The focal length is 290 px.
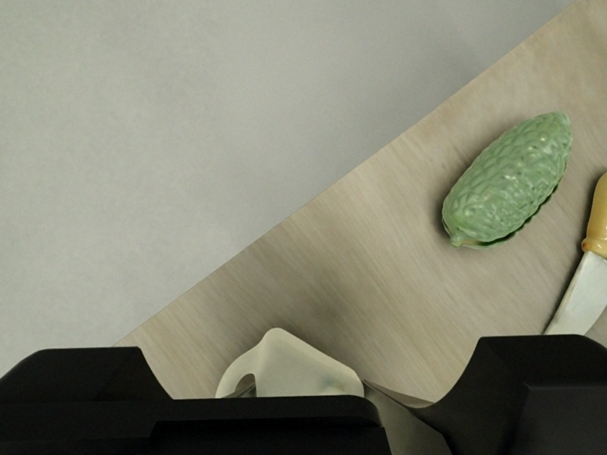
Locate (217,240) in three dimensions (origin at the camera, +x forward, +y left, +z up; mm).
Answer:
(911, 272, -42)

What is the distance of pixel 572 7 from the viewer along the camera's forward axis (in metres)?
0.19

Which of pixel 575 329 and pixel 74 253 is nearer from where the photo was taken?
pixel 575 329

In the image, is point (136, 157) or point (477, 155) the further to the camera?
point (136, 157)

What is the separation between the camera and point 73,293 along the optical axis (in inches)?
34.83

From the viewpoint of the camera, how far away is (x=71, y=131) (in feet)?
2.92

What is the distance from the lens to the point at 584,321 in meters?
0.18

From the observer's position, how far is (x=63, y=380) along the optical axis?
0.04 meters

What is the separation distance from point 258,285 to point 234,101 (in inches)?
34.95

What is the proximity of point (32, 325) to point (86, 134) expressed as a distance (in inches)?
23.96

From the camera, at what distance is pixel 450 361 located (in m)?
0.18

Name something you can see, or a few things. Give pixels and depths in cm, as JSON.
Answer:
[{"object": "green toy vegetable", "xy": [533, 149], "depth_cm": 14.6}]

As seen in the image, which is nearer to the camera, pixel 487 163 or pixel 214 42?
pixel 487 163

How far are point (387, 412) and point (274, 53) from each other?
1.05 metres

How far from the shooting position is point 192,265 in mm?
906

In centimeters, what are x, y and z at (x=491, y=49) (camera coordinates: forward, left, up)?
(97.2, -63.7, 60.3)

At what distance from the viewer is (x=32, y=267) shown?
2.884 feet

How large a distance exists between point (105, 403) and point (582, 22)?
1.000 feet
